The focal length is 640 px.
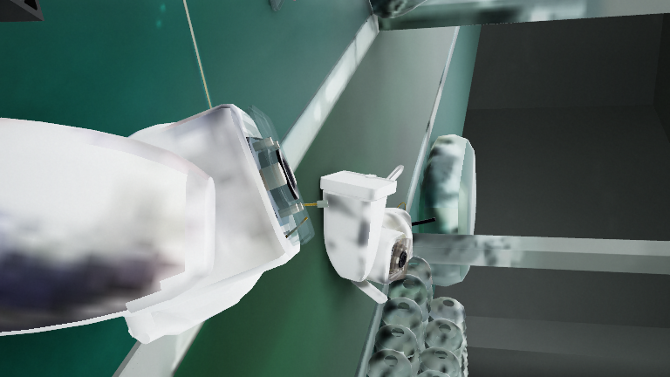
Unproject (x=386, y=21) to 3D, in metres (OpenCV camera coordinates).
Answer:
(0.084, -0.275, 1.047)

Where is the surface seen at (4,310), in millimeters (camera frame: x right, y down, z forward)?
(-94, 35, 181)

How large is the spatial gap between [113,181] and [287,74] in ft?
1.57

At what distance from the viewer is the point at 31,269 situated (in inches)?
7.16

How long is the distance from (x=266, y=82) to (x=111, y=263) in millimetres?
429

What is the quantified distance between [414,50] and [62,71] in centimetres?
120.1

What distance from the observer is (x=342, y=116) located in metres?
0.86

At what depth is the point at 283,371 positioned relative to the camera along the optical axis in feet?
2.13

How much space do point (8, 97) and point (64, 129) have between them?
131mm

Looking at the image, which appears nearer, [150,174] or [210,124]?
[150,174]

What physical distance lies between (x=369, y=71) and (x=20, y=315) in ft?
2.87

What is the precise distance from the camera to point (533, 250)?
45.89 inches

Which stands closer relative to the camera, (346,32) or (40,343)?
(40,343)

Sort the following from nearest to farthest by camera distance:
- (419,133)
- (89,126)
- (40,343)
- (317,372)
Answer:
1. (40,343)
2. (89,126)
3. (317,372)
4. (419,133)

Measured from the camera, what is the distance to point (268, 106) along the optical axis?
1.981 ft

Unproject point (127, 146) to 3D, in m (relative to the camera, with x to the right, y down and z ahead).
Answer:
(-0.063, -0.013, 0.194)

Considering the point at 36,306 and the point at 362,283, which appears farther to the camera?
the point at 362,283

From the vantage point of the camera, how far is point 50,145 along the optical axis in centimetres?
18.4

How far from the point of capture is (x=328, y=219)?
2.522 feet

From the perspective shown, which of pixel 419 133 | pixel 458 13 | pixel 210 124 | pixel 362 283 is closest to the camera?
pixel 210 124

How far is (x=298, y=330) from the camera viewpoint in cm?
69.6

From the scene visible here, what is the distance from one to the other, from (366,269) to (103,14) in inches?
19.22

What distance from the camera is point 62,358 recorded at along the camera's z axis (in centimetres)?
33.3
